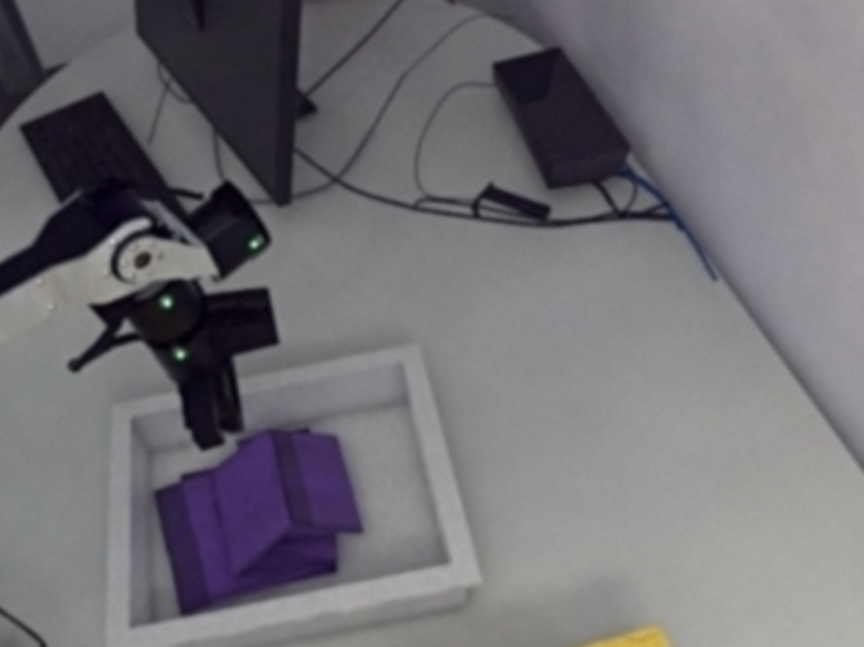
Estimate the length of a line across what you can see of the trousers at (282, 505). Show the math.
True size ~ 20.6 cm
Edge pixels: (163, 538), (352, 486)
Size in the image = sqrt((352 - 163)**2 + (538 - 486)**2) = 196 px
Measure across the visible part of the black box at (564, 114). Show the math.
True size ~ 11.9 cm
Edge pixels: (522, 135), (597, 98)
Size in the image = sqrt((597 - 522)**2 + (135 - 98)**2) = 84 px
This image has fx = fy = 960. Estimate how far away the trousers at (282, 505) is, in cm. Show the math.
Distance = focal length * true size / size in the image = 960 * 20.6 / 196 = 100.9 cm
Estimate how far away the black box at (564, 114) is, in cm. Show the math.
Distance = focal length * true size / size in the image = 960 * 11.9 / 84 = 136.0 cm
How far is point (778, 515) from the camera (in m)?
0.941
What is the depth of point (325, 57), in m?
1.592
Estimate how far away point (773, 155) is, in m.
0.983
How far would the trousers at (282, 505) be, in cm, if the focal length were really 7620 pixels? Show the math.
Distance = focal length * true size / size in the image = 7620 * 20.6 / 196 = 800.9 cm
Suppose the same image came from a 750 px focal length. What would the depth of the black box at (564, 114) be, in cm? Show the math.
Distance = focal length * true size / size in the image = 750 * 11.9 / 84 = 106.2 cm
